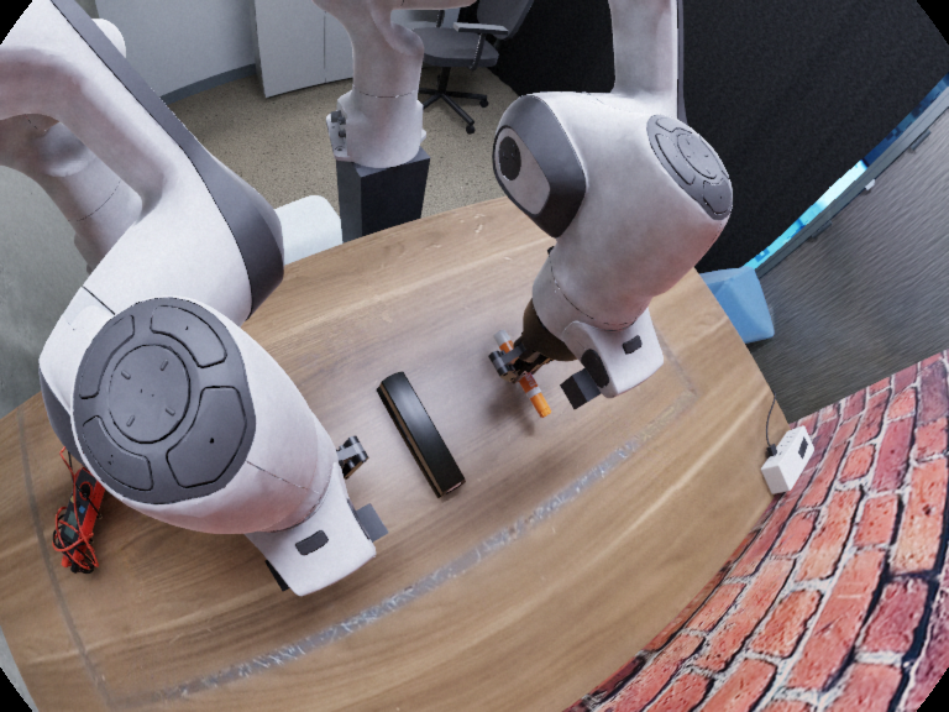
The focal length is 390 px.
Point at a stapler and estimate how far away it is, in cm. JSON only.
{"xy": [394, 389], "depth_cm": 43.0}
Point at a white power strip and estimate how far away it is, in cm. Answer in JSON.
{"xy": [797, 450], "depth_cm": 53.3}
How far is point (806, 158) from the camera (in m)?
1.035
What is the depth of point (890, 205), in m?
0.808
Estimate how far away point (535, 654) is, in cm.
38.0
